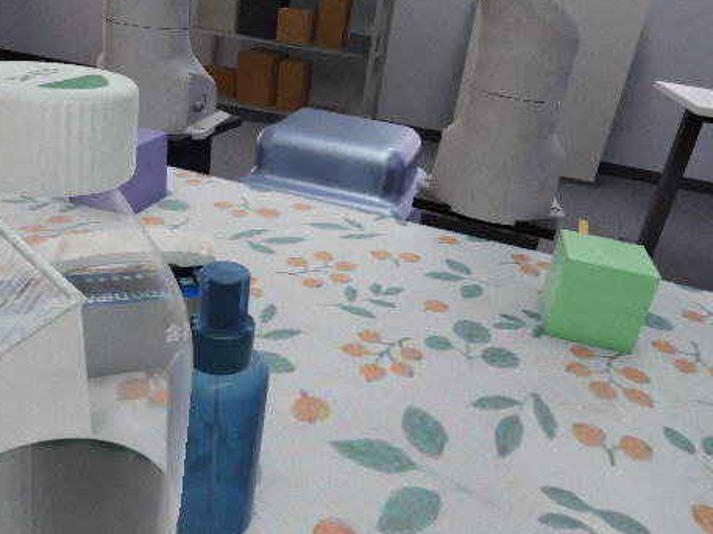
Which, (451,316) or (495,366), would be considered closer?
(495,366)

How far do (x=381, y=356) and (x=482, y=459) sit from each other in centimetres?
11.4

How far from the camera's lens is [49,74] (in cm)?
12.7

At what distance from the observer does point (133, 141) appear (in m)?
0.130

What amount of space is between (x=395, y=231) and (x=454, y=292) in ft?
0.460

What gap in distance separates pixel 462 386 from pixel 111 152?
14.38 inches

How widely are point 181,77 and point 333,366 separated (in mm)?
575

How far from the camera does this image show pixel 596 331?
52.7 centimetres

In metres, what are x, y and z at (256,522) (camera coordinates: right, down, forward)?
(-0.049, 0.126, 0.315)

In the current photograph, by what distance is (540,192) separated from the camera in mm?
770

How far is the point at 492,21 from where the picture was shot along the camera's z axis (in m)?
0.711

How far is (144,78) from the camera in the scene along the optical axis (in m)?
0.851

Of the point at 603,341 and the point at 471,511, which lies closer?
the point at 471,511

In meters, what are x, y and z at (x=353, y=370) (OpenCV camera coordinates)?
(-0.002, 0.072, 0.448)

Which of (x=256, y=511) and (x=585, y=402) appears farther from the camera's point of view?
(x=585, y=402)

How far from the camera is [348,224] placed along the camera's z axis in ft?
2.312

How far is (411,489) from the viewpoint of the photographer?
1.155 ft
